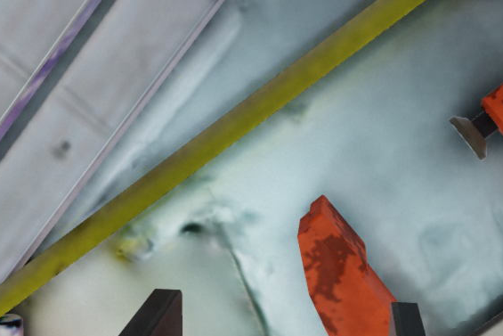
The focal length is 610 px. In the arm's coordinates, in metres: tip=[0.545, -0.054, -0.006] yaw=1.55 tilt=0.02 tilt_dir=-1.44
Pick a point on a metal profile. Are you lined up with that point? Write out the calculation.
Metal profile: at (109, 102)
Going straight down, the gripper lands at: (303, 262)
Gap right in the image ≈ -0.066 m
Gap up in the image ≈ 0.050 m
Image right, in the arm's axes = (cos(yaw), sin(yaw)) = (cos(1.55), sin(1.55)) = (0.021, 1.000)
Image up, in the arm's axes = (-sin(yaw), cos(yaw)) = (-1.000, 0.021)
Move = gap right × image right + gap up × image up = -0.066 × (0.021, 1.000) + 0.050 × (-1.000, 0.021) = (-0.051, -0.065) m
Goal = tip + move = (0.545, -0.054) + (-0.051, -0.065) = (0.494, -0.119) m
Length of the move = √((-0.051)² + (-0.065)²) = 0.083 m
Lined up (within 0.02 m)? 0.083 ≥ 0.02, so no
